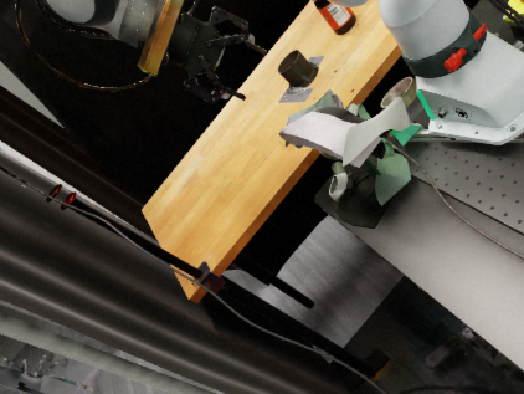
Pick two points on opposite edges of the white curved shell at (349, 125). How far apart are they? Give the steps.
Actual size ≈ 20.5 cm
Edge pixels: (314, 103), (407, 161)
Size in the image = √((407 - 314)² + (161 - 103)²) = 110 px
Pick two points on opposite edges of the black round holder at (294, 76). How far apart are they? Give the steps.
Actual size ≈ 9.3 cm
Edge pixels: (279, 74), (311, 82)
Size in the image = √((311 - 279)² + (82 - 74)²) = 33 px
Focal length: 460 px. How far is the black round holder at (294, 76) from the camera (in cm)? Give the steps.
Distance from the camera = focal length · actual size / size in the image = 460 · 9.3 / 33 = 129.6 cm
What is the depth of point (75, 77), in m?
1.498
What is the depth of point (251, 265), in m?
1.779
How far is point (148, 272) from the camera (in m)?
1.215
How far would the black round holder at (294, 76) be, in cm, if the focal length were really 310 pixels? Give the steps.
Distance from the camera = focal length · actual size / size in the image = 310 · 9.3 / 33 = 87.4 cm
